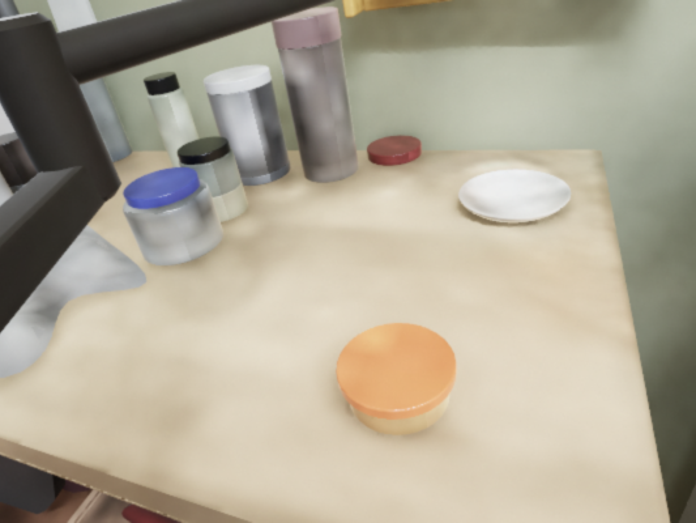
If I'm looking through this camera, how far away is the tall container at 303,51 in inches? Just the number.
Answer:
21.3
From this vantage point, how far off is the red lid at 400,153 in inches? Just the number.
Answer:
25.1
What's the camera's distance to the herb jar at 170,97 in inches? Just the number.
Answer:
27.0
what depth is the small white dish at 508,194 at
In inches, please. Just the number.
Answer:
20.9
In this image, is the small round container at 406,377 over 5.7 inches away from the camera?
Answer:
yes
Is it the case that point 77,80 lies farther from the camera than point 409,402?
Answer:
no
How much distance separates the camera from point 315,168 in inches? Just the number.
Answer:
24.5
